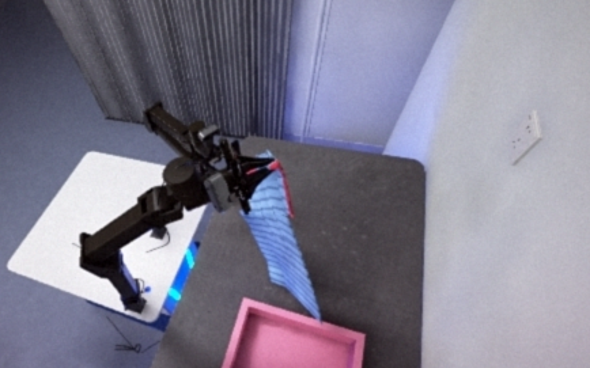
In this photo, of the spot at [464, 103] and the tub at [310, 367], the more distant one is the spot at [464, 103].
By my estimate, the spot at [27, 330] is 5 ft from the camera.
The distance from the camera to the spot at [56, 4] is 6 ft.
From the viewpoint of this photo, the spot at [233, 4] is 6 ft away.
Along the camera's viewing axis, the spot at [173, 80] is 7 ft out.
In this image, the depth of the spot at [303, 365] is roughly 3 ft.
